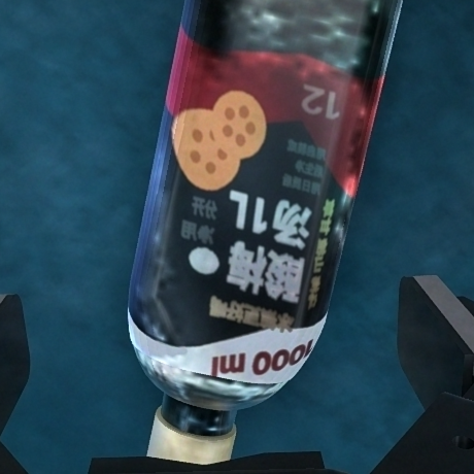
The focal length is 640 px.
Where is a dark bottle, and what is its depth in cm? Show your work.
Pixel: (297, 113)
Edge pixels: (150, 179), (350, 218)
Size in the image = √((350 − 150)² + (218 − 179)²) = 204 px
True size ≈ 6.3 cm
Distance = focal length × true size / size in the image = 640 × 6.3 / 204 = 19.8 cm
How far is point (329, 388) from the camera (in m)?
0.267
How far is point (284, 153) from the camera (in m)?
0.189
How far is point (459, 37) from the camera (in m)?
0.247
